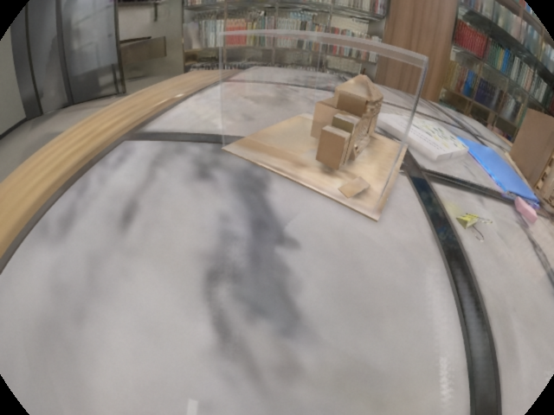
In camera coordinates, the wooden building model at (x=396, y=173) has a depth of 32.1 cm.
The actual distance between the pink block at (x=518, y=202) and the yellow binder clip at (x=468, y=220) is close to 28.0 cm.
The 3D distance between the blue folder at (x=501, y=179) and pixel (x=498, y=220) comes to 24.9 cm.
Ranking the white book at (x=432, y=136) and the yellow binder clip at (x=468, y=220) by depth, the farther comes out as the white book.
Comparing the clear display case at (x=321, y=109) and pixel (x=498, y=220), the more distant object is pixel (x=498, y=220).
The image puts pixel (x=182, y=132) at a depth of 39.2 cm.
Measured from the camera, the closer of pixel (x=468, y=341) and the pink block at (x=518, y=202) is pixel (x=468, y=341).
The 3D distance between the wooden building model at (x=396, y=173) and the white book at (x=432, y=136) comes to 28.8 cm.
